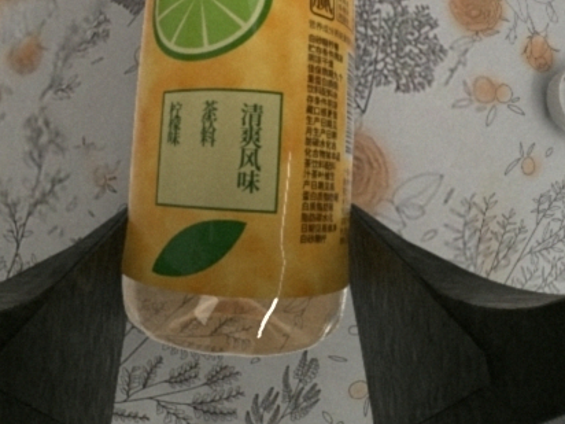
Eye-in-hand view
A straight line from the surface at (73, 338) to the surface at (490, 276) would be 193 mm long.
The surface at (58, 104) lies at roughly 216 mm from the camera.
The 3D distance between the surface at (561, 117) and the surface at (347, 353) comes to 150 mm.
The z-distance from the camera to the surface at (561, 117) is 217 mm.
From the surface at (414, 148) to the surface at (58, 104) it is 167 mm.
The z-distance from the camera to the surface at (71, 313) is 95 mm.
From where the picture was taken, the surface at (347, 353) is about 225 mm away.
